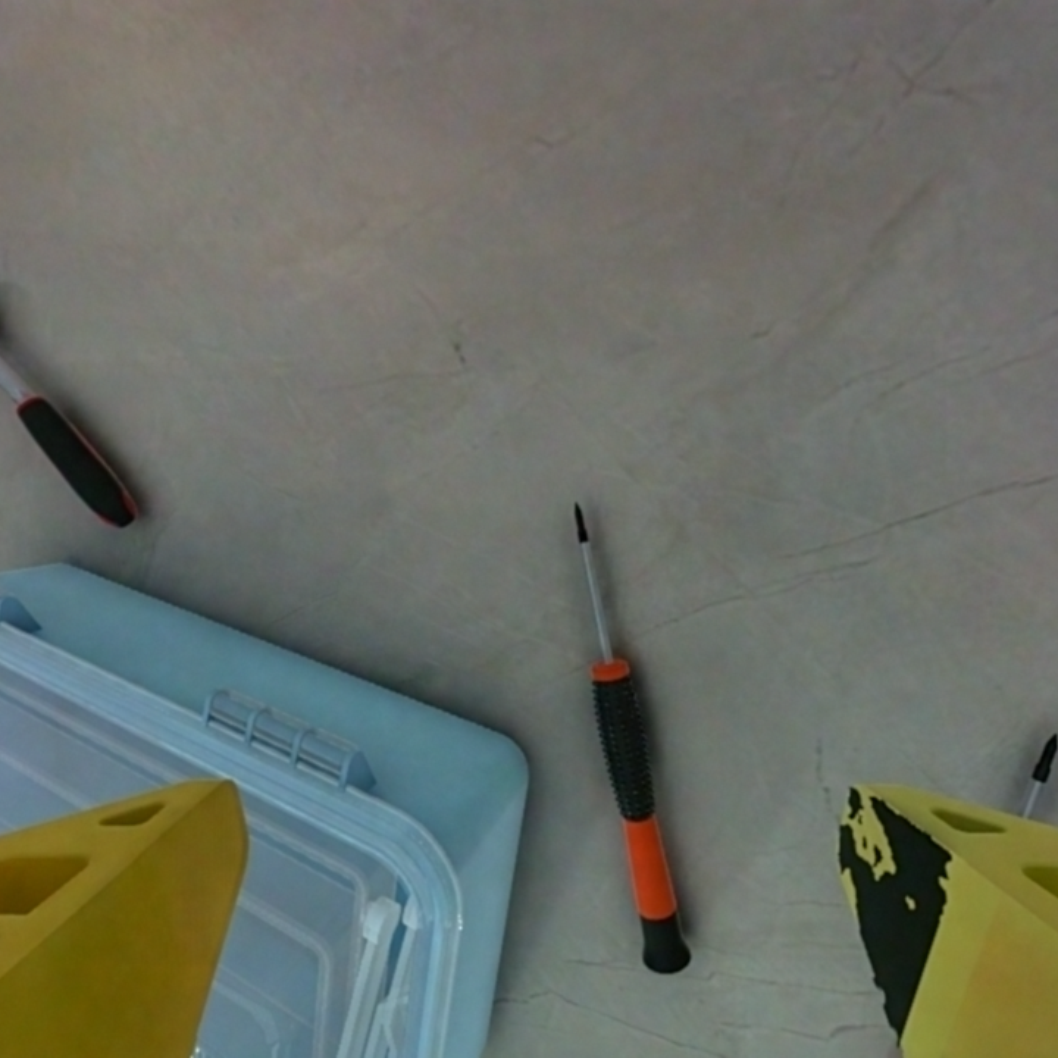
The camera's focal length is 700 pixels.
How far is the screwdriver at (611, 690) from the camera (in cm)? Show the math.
True span ≈ 14.1 cm
Endpoints: (574, 509), (670, 974)
Span in the image = √((670 − 574)² + (974 − 509)²) = 475 px
Distance = focal length × true span ÷ span in the image = 700 × 14.1 ÷ 475 = 20.8 cm
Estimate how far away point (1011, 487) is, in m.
0.160
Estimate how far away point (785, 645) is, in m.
0.189
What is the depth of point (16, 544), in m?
0.346
